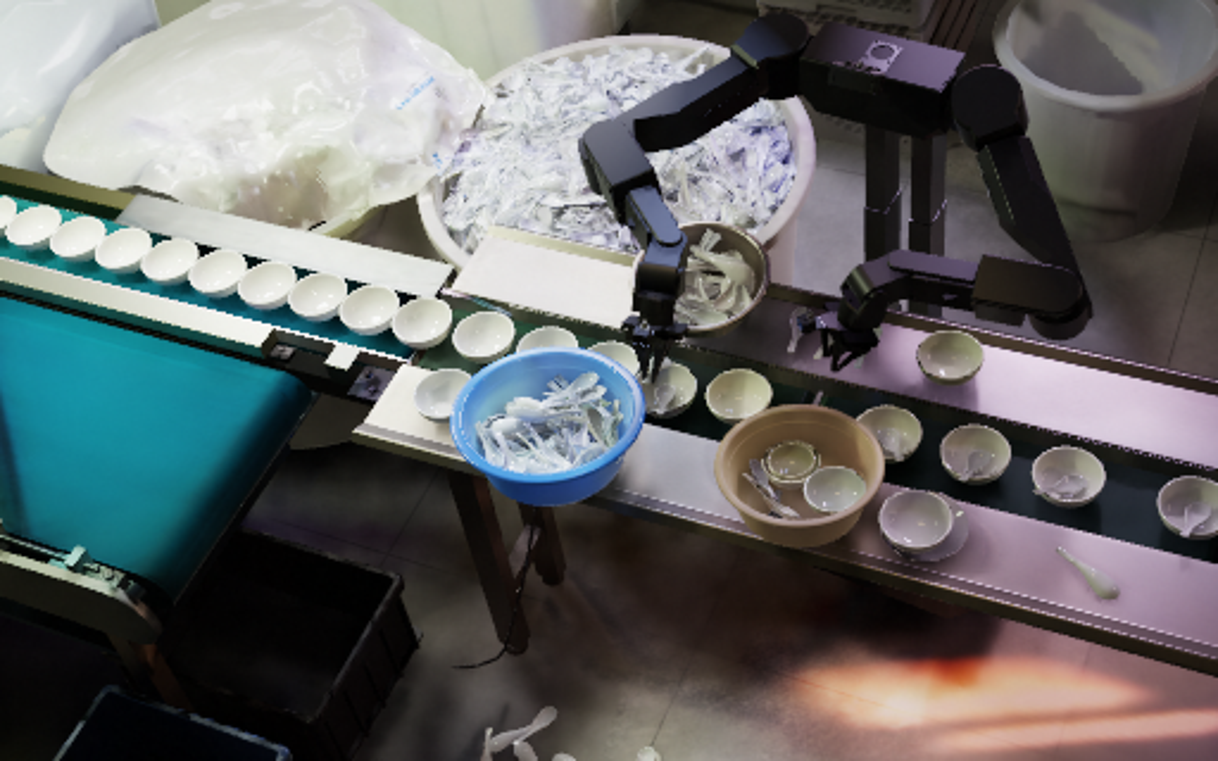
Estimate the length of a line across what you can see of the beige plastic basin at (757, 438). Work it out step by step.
Real size ≈ 26.0 cm
Edge pixels: (747, 417), (853, 523)
Size in pixels = √((853 − 747)² + (523 − 417)²) = 150 px
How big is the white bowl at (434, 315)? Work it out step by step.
Real size ≈ 11.2 cm
Edge pixels: (393, 323), (451, 323)
Size in pixels = 451 − 393 = 58 px
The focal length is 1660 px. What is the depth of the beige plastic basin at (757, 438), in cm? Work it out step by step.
Depth = focal length × real size ÷ size in pixels = 1660 × 26.0 ÷ 150 = 287.7 cm
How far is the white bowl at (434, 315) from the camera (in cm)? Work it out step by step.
Depth = focal length × real size ÷ size in pixels = 1660 × 11.2 ÷ 58 = 320.6 cm
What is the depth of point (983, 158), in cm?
276.1
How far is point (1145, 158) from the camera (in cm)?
413.8
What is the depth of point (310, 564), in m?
3.763
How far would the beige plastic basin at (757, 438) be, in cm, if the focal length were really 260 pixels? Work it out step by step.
Depth = focal length × real size ÷ size in pixels = 260 × 26.0 ÷ 150 = 45.1 cm
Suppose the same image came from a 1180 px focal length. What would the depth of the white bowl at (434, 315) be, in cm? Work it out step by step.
Depth = focal length × real size ÷ size in pixels = 1180 × 11.2 ÷ 58 = 227.9 cm
